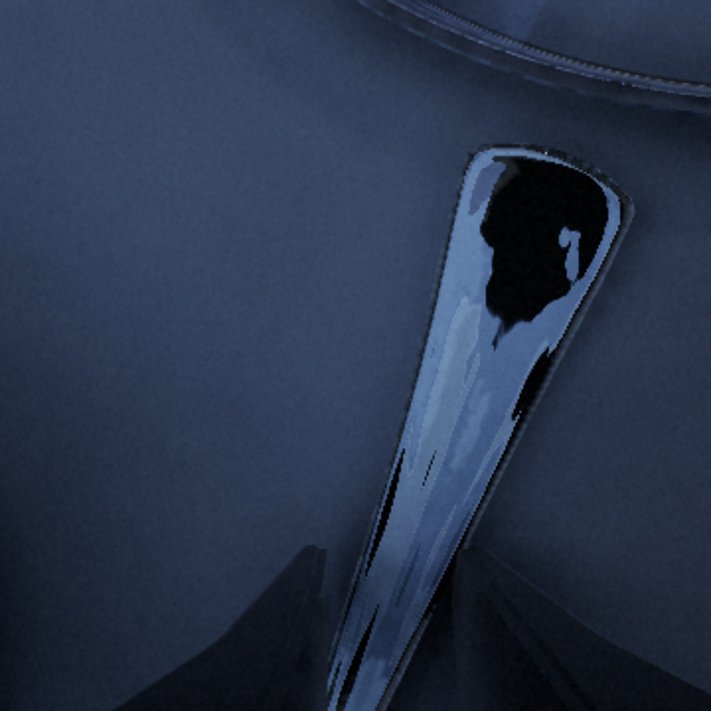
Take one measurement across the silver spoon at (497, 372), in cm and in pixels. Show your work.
Physical size ≈ 5.5 cm
Endpoints: (431, 615), (559, 150)
Apparent size = √((559 - 431)² + (615 - 150)²) = 482 px
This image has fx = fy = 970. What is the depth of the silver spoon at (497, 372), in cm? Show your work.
Depth = focal length × physical size / apparent size = 970 × 5.5 / 482 = 11.1 cm
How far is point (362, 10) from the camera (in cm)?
10.5
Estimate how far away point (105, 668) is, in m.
0.139
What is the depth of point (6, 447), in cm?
13.5
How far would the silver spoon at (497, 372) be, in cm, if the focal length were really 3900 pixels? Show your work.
Depth = focal length × physical size / apparent size = 3900 × 5.5 / 482 = 44.5 cm
